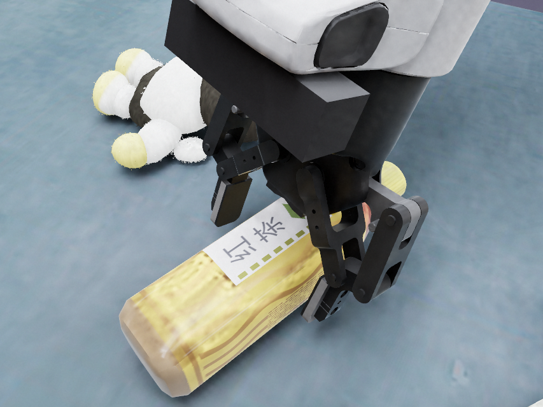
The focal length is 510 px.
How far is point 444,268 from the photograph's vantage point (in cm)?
36.7

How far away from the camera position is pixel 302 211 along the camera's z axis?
283 millimetres

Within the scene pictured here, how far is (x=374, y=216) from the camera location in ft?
0.84

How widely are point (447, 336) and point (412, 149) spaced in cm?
17.1

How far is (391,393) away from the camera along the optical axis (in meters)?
0.31

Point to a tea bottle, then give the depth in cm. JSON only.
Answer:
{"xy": [260, 291], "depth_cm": 29.2}

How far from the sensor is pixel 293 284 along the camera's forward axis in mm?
303

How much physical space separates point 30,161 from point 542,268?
413 millimetres

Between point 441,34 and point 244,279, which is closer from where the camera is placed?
point 441,34

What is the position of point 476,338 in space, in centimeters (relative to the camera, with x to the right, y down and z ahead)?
(13.5, 8.9, 33.4)

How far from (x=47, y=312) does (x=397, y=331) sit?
0.776ft

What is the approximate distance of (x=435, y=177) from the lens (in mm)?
420

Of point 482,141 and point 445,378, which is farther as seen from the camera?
point 482,141

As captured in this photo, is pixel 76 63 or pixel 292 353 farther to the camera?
pixel 76 63

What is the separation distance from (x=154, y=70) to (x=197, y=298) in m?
0.25

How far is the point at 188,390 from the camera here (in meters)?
0.29

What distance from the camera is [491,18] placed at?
0.56 metres

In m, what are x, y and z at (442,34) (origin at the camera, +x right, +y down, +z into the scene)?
(0.067, -0.067, 0.199)
